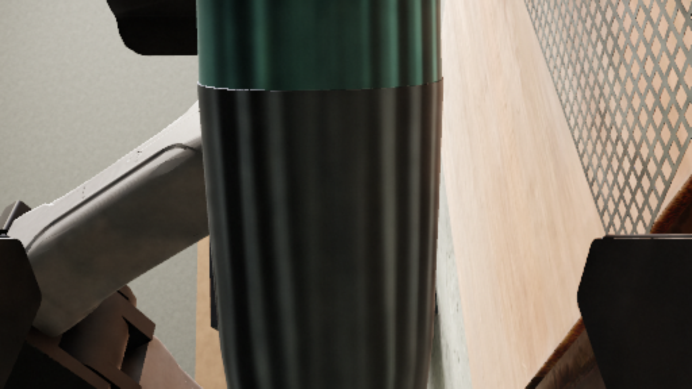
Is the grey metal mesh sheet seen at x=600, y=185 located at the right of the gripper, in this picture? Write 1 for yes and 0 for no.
1
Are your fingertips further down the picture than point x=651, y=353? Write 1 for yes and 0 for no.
0
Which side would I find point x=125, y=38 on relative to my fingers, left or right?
Left
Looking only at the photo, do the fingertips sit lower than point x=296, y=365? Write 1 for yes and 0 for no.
0
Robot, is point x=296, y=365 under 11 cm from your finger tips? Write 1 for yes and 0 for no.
1
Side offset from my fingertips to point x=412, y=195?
Right 2.0 cm
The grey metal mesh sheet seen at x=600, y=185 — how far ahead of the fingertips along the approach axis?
32.6 cm
